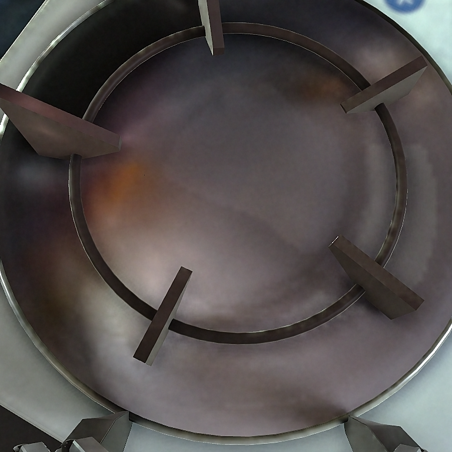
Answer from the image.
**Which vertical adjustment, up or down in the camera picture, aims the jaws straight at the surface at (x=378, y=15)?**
Up

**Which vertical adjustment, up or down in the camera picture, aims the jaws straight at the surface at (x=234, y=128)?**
Up

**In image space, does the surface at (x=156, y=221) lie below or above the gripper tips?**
Above

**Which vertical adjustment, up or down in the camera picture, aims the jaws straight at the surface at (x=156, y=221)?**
Up

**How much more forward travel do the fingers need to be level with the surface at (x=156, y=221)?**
0.8cm

